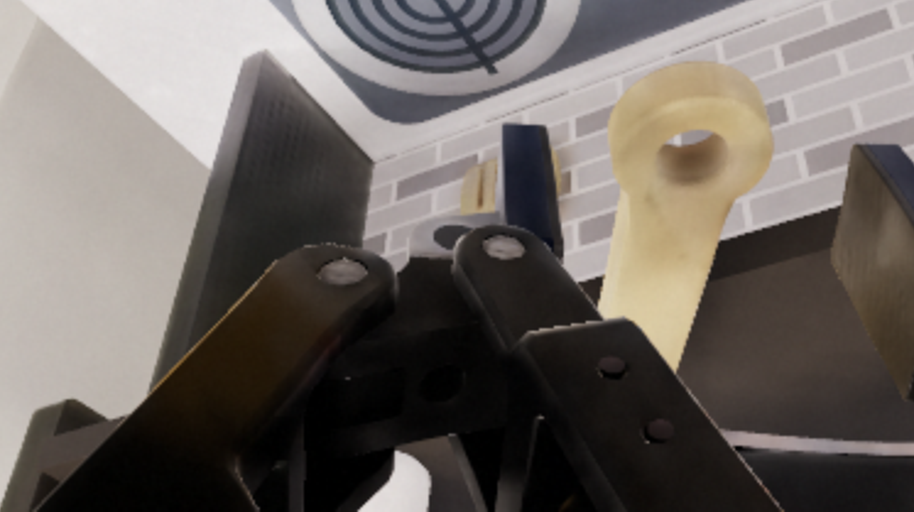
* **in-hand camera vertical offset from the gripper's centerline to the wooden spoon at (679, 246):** 2.2 cm down
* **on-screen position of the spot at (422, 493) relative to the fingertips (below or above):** below
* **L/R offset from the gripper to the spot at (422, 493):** 4.8 cm to the left
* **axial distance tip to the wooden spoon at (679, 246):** 1.9 cm
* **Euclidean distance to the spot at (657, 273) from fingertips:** 3.7 cm
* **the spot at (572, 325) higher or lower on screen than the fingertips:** lower
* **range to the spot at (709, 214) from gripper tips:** 2.2 cm
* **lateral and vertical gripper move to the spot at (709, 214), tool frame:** 0.8 cm to the right / 1.4 cm down
